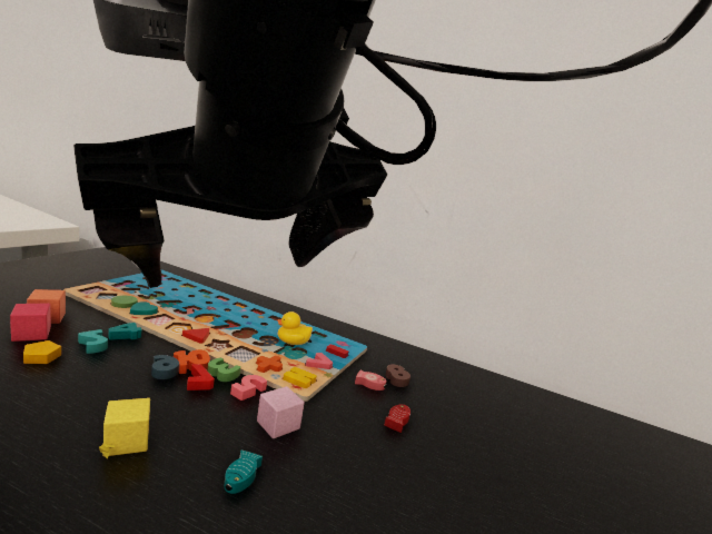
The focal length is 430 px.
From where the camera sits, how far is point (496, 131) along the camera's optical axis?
24.33 inches

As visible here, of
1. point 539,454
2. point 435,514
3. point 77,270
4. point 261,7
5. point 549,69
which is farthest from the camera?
point 77,270

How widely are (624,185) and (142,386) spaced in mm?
657

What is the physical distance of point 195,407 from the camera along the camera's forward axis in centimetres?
46.5

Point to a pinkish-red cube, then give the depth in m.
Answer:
(37,328), 0.536 m

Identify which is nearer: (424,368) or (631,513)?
(631,513)

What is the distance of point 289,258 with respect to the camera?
0.798 m

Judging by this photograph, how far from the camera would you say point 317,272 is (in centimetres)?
78.0

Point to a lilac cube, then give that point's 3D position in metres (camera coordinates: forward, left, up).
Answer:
(285, 414), at (0.436, 0.071, -0.150)

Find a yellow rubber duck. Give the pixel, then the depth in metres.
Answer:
[292, 325], 0.617 metres

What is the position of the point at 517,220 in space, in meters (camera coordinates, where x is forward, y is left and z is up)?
(0.629, -0.243, 0.069)

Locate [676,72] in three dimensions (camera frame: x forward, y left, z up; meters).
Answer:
(0.522, -0.407, 0.246)

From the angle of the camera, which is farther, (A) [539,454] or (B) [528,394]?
(B) [528,394]

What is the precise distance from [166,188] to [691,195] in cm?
63.3

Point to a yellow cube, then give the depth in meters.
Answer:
(122, 427), 0.379 meters

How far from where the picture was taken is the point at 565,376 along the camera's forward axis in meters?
0.642

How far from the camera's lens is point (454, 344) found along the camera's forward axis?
70.3 cm

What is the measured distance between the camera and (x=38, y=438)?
39.0cm

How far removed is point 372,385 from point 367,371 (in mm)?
47

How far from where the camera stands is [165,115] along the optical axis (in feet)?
2.786

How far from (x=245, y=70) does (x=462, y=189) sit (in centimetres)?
55.7
